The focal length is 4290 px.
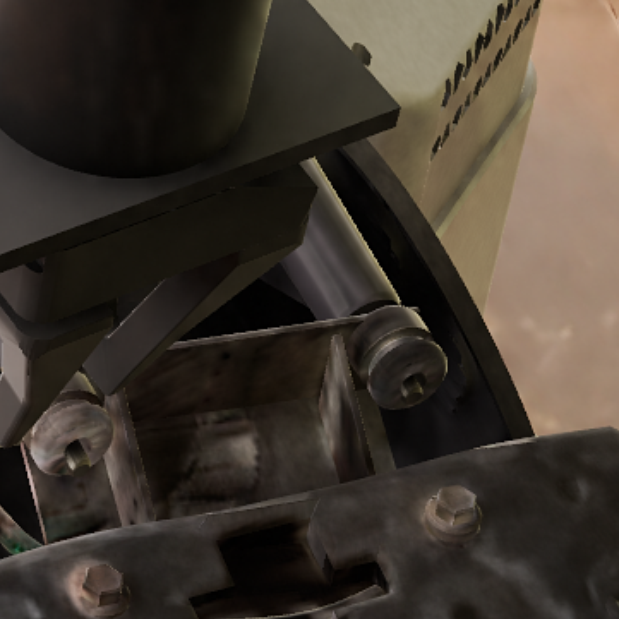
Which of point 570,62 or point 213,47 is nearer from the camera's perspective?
point 213,47

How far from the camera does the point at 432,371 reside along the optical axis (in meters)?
1.02

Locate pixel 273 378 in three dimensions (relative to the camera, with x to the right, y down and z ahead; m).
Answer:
(-0.009, 0.016, 1.021)

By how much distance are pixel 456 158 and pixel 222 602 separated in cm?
96.9

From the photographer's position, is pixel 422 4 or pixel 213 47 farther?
pixel 422 4

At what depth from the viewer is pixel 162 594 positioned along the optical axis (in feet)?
3.18

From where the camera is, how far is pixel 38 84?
84.1cm

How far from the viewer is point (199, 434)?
3.330 feet

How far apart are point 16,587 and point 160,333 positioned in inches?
3.00

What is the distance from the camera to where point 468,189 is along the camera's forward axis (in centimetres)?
196.2

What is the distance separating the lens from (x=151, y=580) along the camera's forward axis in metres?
0.97

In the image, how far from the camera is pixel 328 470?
102.8 centimetres

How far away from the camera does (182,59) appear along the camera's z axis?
832mm

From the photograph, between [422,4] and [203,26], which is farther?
[422,4]

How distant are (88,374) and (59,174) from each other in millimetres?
145

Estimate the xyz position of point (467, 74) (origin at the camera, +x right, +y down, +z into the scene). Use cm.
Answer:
(6.9, -10.3, 188.6)

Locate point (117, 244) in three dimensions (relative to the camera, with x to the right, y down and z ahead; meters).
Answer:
(-0.038, -0.013, 0.859)

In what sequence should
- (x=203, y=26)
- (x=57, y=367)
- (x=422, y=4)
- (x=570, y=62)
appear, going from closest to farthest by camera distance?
1. (x=203, y=26)
2. (x=57, y=367)
3. (x=422, y=4)
4. (x=570, y=62)

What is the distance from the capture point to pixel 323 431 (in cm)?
103.0

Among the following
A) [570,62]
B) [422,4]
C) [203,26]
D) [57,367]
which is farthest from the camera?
[570,62]

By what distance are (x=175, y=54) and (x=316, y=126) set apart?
0.05 meters

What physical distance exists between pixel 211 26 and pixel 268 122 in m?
0.05

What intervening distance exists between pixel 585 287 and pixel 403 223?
1.24 m
